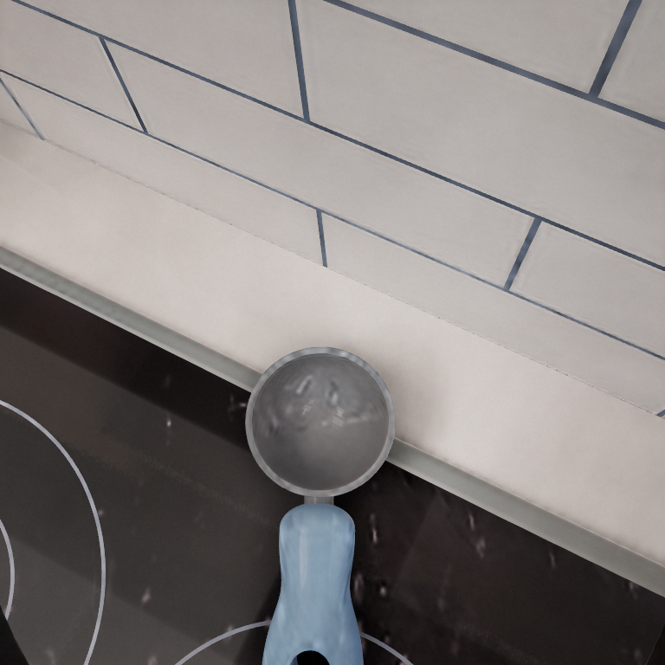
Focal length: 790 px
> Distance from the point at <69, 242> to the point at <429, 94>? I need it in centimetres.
14.0 cm
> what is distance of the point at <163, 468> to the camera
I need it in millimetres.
207 mm
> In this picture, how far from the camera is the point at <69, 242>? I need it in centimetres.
23.4 cm
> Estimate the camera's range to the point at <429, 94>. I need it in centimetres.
13.2 cm
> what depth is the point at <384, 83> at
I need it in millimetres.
135 mm
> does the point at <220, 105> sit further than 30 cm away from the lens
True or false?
false
